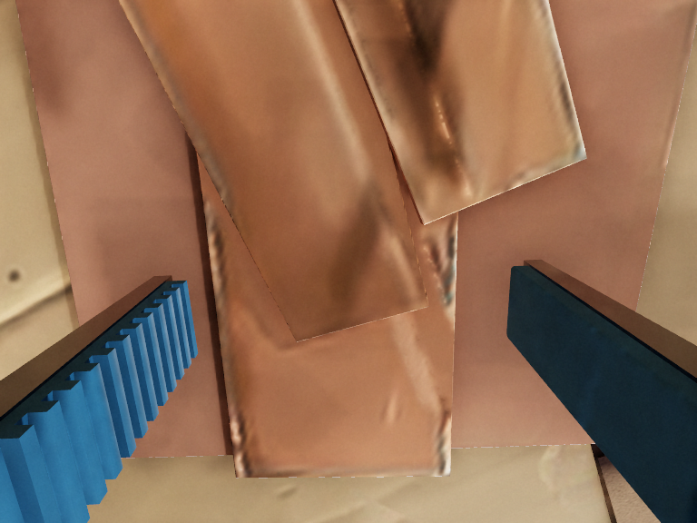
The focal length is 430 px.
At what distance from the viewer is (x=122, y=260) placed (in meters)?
0.109

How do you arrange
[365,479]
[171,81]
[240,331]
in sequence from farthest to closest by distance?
[365,479]
[240,331]
[171,81]

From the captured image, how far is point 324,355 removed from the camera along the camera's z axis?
11.4cm

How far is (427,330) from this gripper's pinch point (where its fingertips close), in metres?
0.033

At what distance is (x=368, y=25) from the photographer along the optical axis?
3.40 inches

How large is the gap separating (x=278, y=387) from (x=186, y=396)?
1.06 inches

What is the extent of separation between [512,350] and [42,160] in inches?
5.13

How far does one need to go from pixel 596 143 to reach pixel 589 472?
0.101 m

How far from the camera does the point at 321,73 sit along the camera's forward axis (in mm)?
91

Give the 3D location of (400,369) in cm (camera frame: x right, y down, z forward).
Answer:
(1.4, 2.9, 11.5)

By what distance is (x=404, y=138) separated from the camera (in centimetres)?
9.3

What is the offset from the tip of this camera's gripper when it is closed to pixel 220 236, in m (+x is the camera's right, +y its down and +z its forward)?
(-0.031, -0.016, 0.016)

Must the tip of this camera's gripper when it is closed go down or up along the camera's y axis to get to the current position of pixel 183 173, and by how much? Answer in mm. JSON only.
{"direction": "up", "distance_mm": 31}

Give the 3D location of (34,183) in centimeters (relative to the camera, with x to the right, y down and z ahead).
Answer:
(-7.8, -1.9, 10.7)

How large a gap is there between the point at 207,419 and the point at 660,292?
0.131 metres

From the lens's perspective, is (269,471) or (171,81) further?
(269,471)

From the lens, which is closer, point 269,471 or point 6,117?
point 6,117

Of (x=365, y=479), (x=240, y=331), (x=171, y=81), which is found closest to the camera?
(x=171, y=81)

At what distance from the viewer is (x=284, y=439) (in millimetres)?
121

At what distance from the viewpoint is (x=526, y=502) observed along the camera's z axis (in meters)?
0.138

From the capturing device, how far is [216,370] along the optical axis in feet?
0.388

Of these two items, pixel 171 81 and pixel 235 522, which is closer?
pixel 171 81

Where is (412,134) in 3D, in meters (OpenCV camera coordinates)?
(0.014, -0.027, 0.093)

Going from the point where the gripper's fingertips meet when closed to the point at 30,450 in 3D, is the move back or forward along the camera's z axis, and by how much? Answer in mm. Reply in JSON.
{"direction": "back", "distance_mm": 46}

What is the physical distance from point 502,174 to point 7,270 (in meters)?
0.127

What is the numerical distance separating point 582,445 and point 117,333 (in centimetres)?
13.4

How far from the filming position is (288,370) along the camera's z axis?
0.115 m
